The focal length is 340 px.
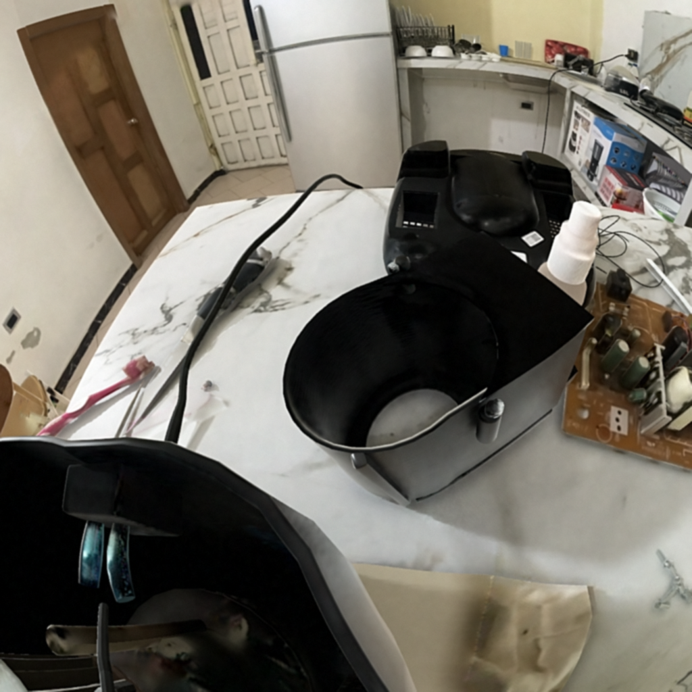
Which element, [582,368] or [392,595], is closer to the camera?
[392,595]

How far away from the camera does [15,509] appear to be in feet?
0.287

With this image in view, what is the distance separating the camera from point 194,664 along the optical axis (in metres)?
0.067

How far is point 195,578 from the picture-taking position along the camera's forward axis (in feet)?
0.481

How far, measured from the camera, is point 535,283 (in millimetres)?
120

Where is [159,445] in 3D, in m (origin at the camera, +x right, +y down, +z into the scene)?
(-0.035, 0.019, 0.055)

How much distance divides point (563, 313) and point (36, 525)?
0.253m

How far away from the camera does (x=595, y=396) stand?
18.7 centimetres

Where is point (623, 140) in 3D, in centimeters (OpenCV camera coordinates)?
(125.0, -92.5, 95.0)

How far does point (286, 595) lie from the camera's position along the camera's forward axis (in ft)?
0.468

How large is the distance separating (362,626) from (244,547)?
0.383 feet

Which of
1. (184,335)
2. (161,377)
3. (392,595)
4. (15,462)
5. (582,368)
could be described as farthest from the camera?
(184,335)

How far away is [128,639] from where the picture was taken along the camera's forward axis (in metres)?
0.059

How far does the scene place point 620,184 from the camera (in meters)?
0.968

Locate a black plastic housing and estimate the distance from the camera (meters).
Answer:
(463,293), 0.130 meters

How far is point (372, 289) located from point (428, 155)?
0.182 metres

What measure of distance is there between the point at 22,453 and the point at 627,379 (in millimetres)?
320

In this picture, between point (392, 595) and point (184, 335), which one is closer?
point (392, 595)
